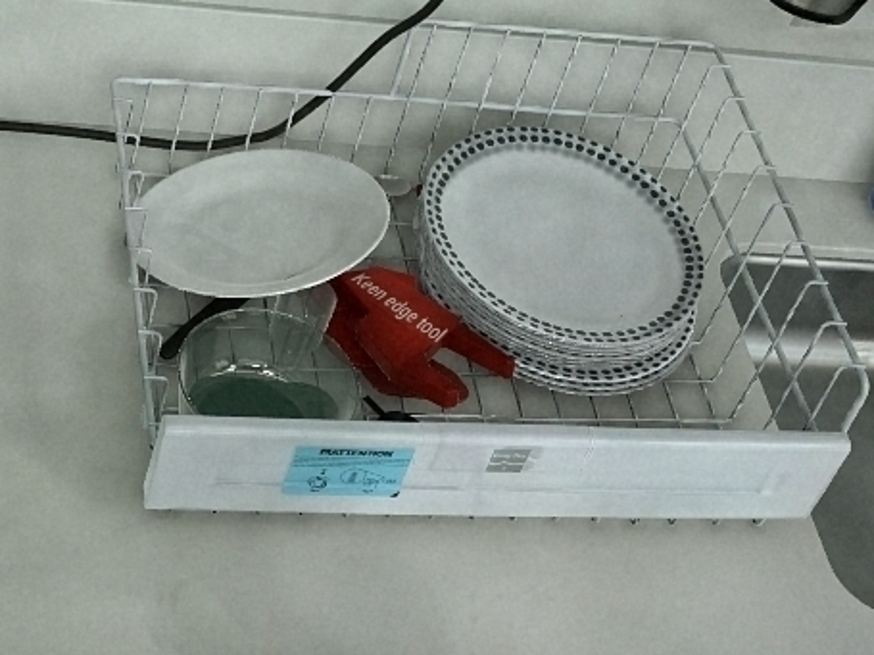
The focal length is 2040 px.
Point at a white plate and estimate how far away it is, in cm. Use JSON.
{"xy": [615, 241], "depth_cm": 186.0}
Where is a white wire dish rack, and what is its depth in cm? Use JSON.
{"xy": [556, 475], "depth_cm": 159.9}
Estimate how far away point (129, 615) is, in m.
1.536
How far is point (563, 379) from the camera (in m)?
1.753
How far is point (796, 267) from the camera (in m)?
2.007
